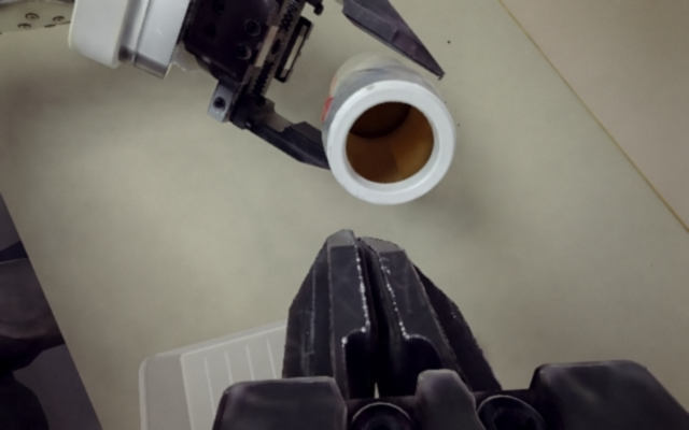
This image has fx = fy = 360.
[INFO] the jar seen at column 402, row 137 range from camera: 0.206 m.
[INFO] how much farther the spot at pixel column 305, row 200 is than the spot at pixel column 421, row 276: 0.175 m.
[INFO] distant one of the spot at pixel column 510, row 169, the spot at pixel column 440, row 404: The spot at pixel column 510, row 169.
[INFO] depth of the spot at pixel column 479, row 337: 0.236 m.
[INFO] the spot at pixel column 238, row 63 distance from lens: 0.154 m.
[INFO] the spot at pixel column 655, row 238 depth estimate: 0.253 m.
